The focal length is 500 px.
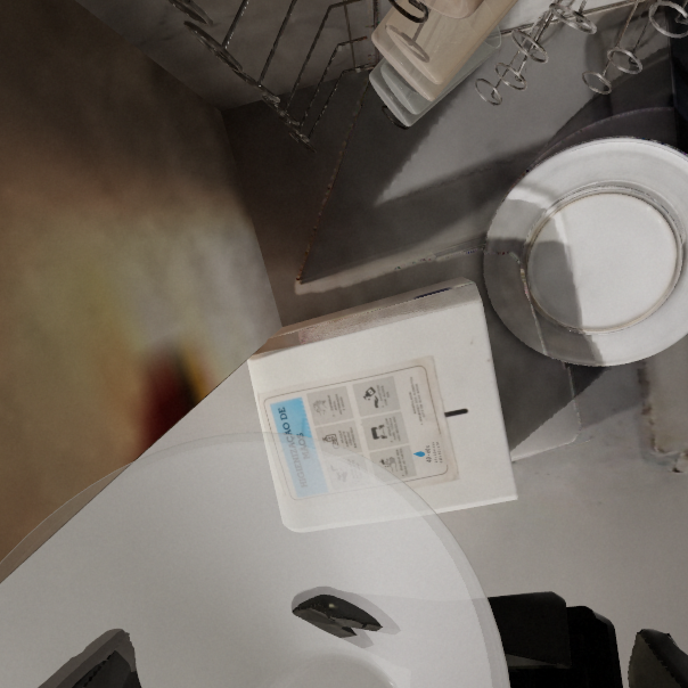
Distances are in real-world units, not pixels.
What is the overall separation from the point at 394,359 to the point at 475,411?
112 millimetres

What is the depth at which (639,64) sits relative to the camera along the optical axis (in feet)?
1.59

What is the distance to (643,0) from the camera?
0.58 m

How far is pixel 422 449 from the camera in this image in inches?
23.13

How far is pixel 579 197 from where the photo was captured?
566mm

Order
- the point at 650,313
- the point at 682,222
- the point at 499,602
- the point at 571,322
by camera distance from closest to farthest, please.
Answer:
the point at 499,602
the point at 682,222
the point at 650,313
the point at 571,322

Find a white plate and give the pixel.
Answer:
[586,234]

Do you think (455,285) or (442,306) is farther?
(455,285)

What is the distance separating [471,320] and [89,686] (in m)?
0.52

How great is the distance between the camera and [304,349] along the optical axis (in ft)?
1.94

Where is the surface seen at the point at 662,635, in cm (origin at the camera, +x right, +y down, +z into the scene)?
(5.5, 5.0, 8.1)

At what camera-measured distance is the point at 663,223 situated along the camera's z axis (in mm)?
541

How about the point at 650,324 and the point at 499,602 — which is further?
the point at 650,324

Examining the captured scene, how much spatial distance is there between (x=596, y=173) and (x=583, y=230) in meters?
0.06

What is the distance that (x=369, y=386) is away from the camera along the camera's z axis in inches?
22.97

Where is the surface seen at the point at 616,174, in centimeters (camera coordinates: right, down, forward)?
(30.8, -18.9, 55.2)

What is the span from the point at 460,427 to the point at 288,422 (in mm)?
206

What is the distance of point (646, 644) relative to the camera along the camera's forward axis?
8.0cm
